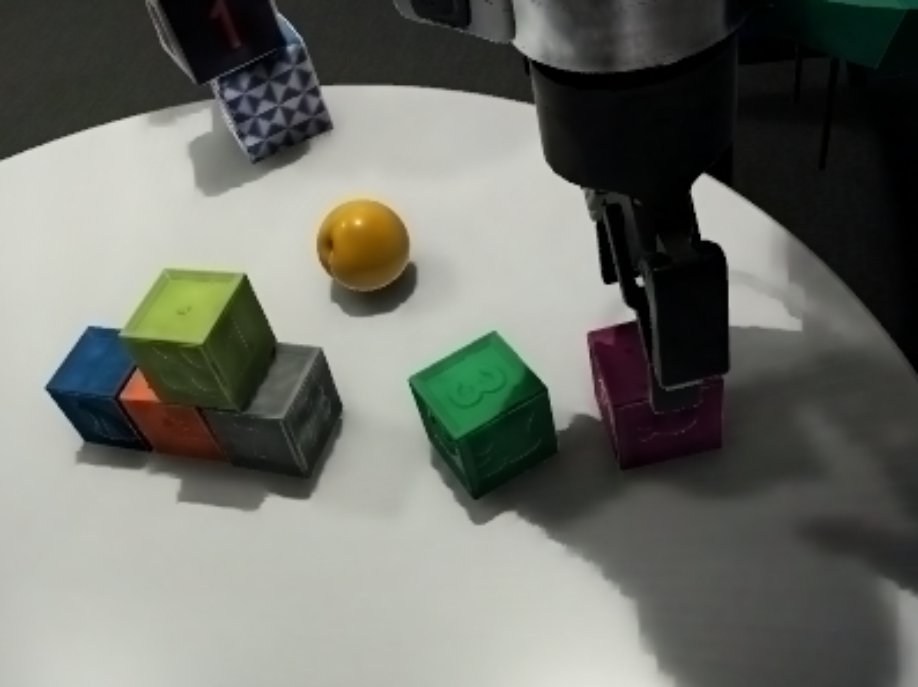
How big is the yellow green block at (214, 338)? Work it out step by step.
Physical span ~ 8.6 cm
Opposite edges: (122, 327), (274, 346)
Apparent span = sqrt((274 - 122)**2 + (346 - 327)**2) = 153 px
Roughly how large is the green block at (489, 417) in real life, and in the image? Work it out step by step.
Physical span ~ 7.3 cm
Opposite edges: (453, 354), (522, 472)
Apparent span = sqrt((522 - 453)**2 + (472 - 354)**2) = 137 px
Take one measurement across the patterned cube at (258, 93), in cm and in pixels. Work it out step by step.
Physical span ~ 7.9 cm
Opposite edges: (222, 110), (313, 69)
Apparent span = sqrt((313 - 222)**2 + (110 - 69)**2) = 100 px
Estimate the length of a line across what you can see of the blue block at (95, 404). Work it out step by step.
Physical span ~ 7.1 cm
Opposite edges: (82, 335), (104, 446)
Apparent span = sqrt((104 - 82)**2 + (446 - 335)**2) = 113 px
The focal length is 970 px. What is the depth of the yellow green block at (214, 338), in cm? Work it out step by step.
Depth = focal length * physical span / apparent span = 970 * 8.6 / 153 = 54.5 cm
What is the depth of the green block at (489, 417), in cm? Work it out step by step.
Depth = focal length * physical span / apparent span = 970 * 7.3 / 137 = 51.7 cm
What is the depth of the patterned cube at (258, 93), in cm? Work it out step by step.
Depth = focal length * physical span / apparent span = 970 * 7.9 / 100 = 76.6 cm
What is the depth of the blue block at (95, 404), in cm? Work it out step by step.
Depth = focal length * physical span / apparent span = 970 * 7.1 / 113 = 60.9 cm
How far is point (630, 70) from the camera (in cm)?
32.0
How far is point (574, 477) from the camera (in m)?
0.510
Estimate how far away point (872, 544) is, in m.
0.444
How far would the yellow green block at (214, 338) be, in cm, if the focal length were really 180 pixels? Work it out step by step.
Depth = focal length * physical span / apparent span = 180 * 8.6 / 153 = 10.1 cm
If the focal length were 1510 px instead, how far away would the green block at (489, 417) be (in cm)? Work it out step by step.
Depth = focal length * physical span / apparent span = 1510 * 7.3 / 137 = 80.5 cm
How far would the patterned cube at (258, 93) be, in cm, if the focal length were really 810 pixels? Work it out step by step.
Depth = focal length * physical span / apparent span = 810 * 7.9 / 100 = 64.0 cm
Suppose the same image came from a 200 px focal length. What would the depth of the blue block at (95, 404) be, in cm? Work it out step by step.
Depth = focal length * physical span / apparent span = 200 * 7.1 / 113 = 12.6 cm
